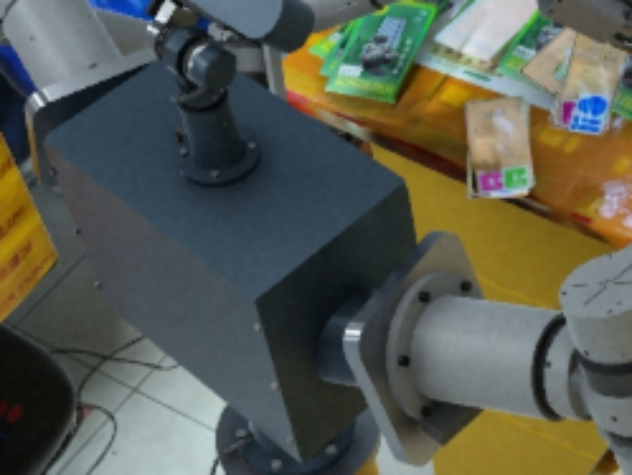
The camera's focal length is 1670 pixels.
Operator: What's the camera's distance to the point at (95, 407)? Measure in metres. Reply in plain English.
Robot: 3.15 m from the camera.
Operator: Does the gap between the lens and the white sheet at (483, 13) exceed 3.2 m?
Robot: No.
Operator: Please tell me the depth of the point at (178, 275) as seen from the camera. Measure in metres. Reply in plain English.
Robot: Close to 1.36 m.
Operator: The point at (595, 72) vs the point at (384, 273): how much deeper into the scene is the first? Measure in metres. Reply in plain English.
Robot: By about 0.70 m.
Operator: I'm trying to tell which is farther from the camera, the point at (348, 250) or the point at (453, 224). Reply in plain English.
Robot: The point at (453, 224) lies farther out.
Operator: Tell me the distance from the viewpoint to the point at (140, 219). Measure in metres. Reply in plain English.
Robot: The point at (140, 219) sits about 1.34 m away.
